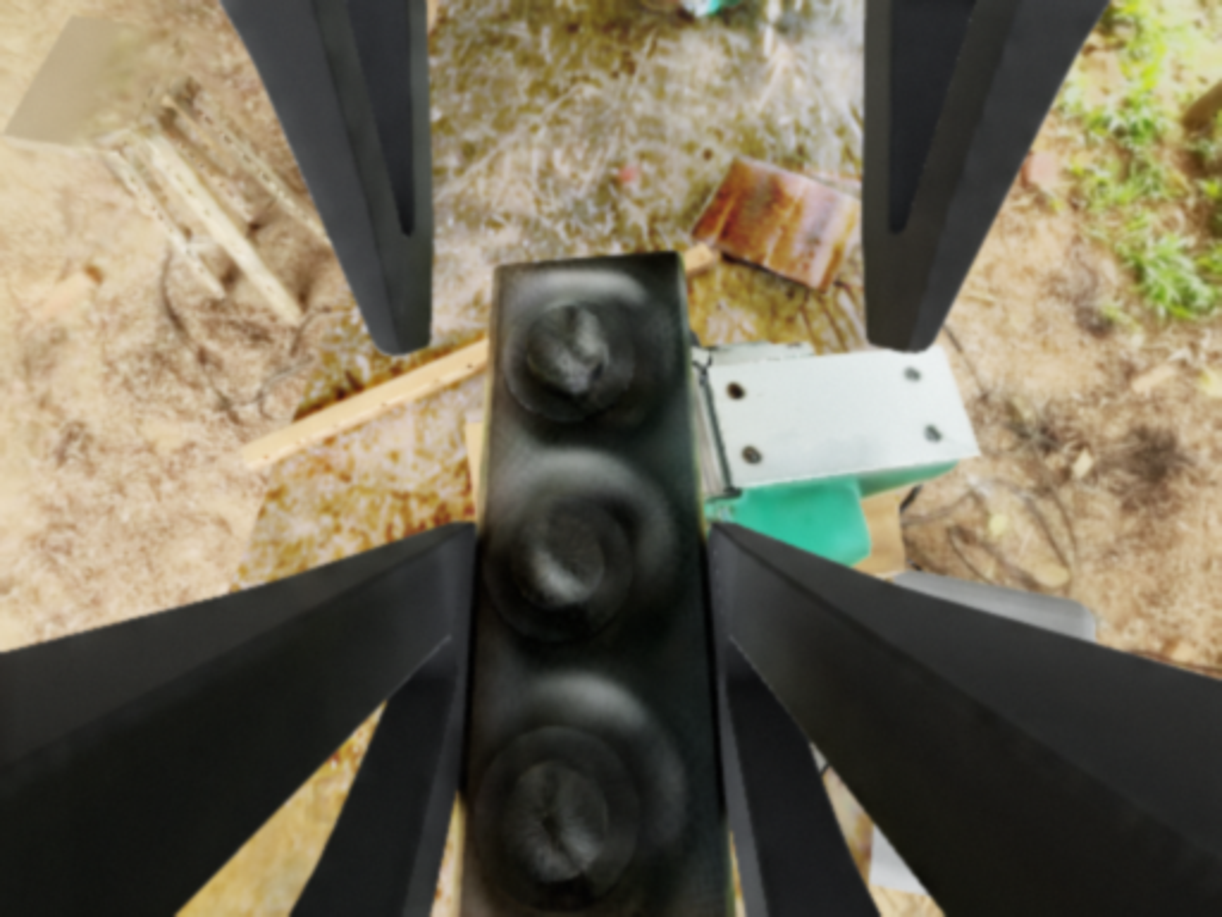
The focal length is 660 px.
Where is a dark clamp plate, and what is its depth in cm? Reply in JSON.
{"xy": [614, 457], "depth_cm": 7.8}
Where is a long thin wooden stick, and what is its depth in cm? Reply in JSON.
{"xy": [318, 428], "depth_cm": 52.4}
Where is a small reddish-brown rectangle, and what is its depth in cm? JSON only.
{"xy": [815, 223], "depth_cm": 59.4}
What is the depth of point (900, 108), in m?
0.09
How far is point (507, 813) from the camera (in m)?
0.06
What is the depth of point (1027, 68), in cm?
6.4
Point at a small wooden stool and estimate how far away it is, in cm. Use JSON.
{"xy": [82, 106], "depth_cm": 104.8}
